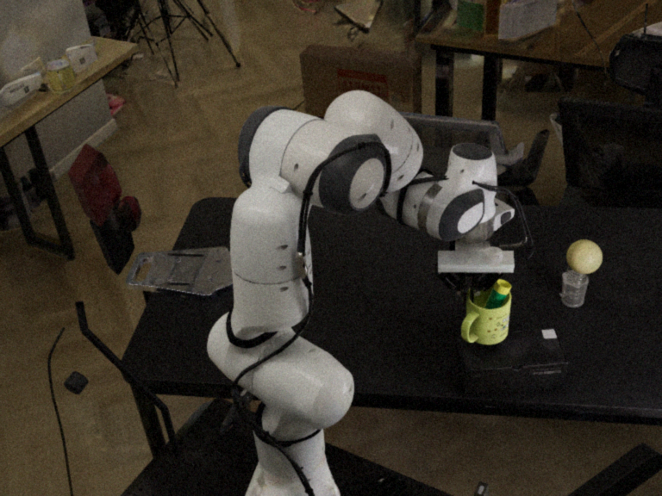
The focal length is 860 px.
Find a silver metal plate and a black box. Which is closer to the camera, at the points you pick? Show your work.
Silver metal plate: pixel (196, 274), depth ≈ 208.9 cm
Black box: pixel (520, 347), depth ≈ 174.0 cm
Comparison: 174.0 < 208.9
Answer: black box
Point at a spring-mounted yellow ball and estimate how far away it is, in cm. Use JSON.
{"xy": [580, 261], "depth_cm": 180.4}
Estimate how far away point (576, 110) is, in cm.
220.7
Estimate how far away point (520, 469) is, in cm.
248.2
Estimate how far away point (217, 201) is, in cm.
235.9
